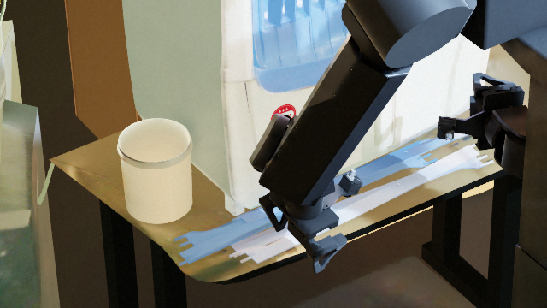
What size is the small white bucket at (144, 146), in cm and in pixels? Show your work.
True span ≈ 17.0 cm
Edges: (154, 119), (154, 223)
Span in the image = 223 - 119 = 104 px
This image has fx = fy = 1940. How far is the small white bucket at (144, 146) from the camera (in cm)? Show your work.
Distance = focal length · true span / span in the image = 1940 · 17.0 / 104 = 317.1 cm
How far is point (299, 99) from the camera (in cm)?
304.2
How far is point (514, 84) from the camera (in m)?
2.958
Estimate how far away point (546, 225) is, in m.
2.497
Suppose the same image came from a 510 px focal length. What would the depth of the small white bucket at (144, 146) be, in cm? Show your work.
Distance = focal length · true span / span in the image = 510 · 17.0 / 104 = 83.4 cm
